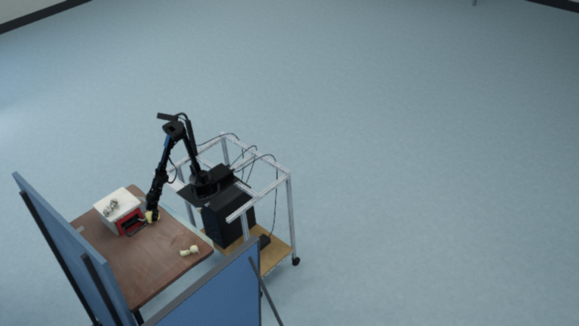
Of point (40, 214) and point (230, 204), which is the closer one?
point (40, 214)

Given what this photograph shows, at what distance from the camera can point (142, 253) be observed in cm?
204.5

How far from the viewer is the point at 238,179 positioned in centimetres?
234.2

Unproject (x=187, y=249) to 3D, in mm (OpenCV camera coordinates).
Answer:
(-421, 355, 2049)

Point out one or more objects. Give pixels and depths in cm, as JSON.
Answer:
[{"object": "cream drawer box", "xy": [125, 207], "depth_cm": 211.2}]

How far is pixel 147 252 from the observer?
2.049 m

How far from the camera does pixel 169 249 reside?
2.055 m

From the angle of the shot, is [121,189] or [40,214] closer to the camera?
[40,214]

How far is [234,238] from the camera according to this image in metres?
2.766

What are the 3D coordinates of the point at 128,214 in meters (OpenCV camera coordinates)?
(-0.679, 0.218, 2.101)

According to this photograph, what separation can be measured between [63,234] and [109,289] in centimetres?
29.0

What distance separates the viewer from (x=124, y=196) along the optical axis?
7.092 ft

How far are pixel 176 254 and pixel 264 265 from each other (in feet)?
2.368

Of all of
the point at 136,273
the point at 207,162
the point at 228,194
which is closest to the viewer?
the point at 136,273

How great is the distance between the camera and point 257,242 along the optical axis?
197.5 cm

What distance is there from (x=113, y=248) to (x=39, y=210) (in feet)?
1.067

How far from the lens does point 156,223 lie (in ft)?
7.118

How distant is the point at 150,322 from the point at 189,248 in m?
0.401
